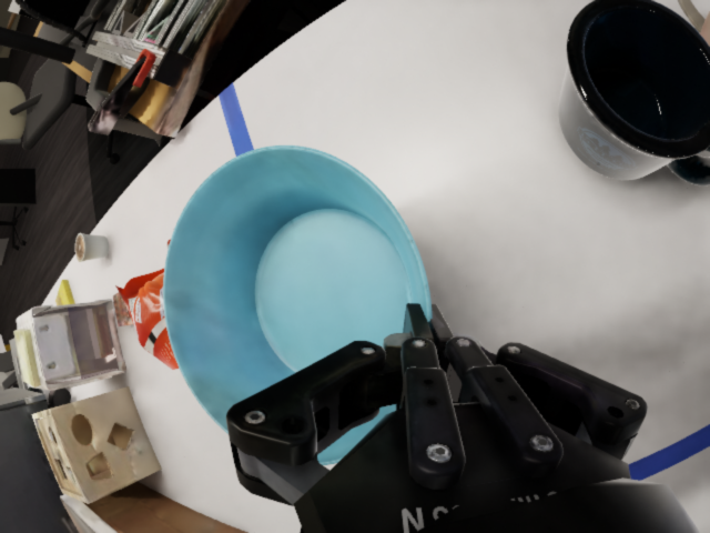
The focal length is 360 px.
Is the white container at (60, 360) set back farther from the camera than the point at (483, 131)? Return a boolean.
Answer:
true
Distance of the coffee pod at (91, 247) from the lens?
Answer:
43.2 cm
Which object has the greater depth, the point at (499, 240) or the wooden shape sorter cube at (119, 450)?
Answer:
the wooden shape sorter cube at (119, 450)
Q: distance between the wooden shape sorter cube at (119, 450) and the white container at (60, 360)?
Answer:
15.5 cm
